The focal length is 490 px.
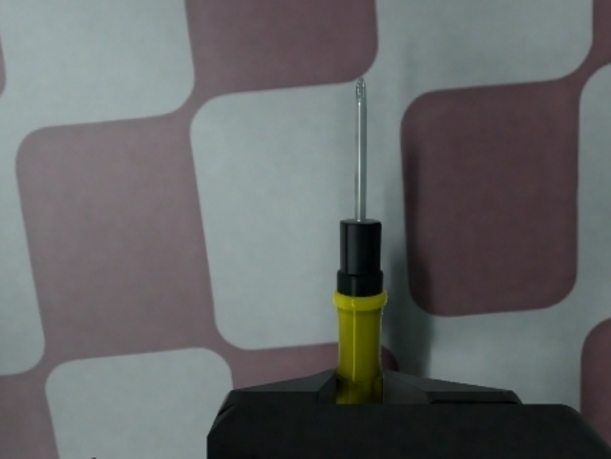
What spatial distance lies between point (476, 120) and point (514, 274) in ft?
0.195

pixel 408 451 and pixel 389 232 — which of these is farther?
pixel 389 232

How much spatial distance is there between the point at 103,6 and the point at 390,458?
0.554ft

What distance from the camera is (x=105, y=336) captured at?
0.194m

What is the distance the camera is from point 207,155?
0.181m

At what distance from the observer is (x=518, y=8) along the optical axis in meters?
0.167

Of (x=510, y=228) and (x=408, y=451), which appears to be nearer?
(x=408, y=451)

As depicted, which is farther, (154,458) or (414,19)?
(154,458)

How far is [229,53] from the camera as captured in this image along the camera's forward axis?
6.88 inches

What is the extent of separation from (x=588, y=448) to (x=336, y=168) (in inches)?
4.84

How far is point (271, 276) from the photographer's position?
0.613ft

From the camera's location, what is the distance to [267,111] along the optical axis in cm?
17.7

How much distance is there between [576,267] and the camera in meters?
0.180

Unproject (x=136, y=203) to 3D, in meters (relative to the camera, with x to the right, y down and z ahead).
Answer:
(-0.061, -0.009, 0.185)

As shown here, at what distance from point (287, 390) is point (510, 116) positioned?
129 mm

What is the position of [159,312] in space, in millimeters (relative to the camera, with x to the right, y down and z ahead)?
(-55, 32, 191)

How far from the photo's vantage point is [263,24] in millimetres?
173
